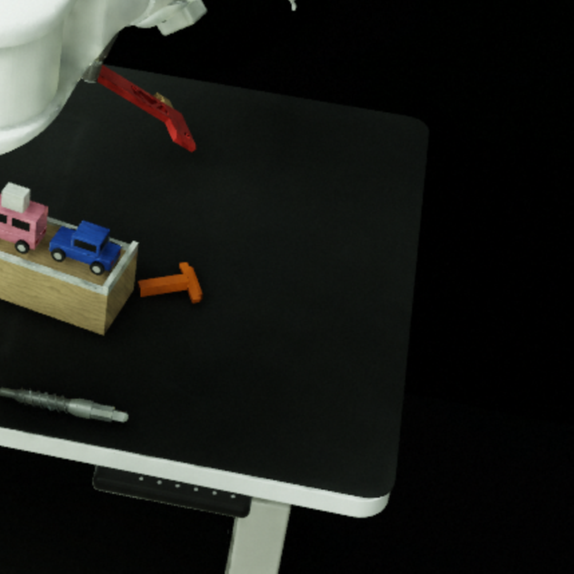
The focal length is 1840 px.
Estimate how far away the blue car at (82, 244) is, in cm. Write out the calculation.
Physical size ~ 6.8 cm
Edges: (54, 235), (118, 257)
Size in the image = sqrt((118 - 54)**2 + (257 - 235)**2) = 68 px
Depth = focal length * physical size / size in the image = 1840 * 6.8 / 68 = 184.0 cm
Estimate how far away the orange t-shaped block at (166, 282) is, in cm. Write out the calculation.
Physical size ~ 6.2 cm
Edges: (137, 282), (198, 282)
Size in the image = 198 - 137 = 61 px
Depth = focal length * physical size / size in the image = 1840 * 6.2 / 61 = 187.0 cm
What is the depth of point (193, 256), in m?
1.920
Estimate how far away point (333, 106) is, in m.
2.139
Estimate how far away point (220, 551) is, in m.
2.472
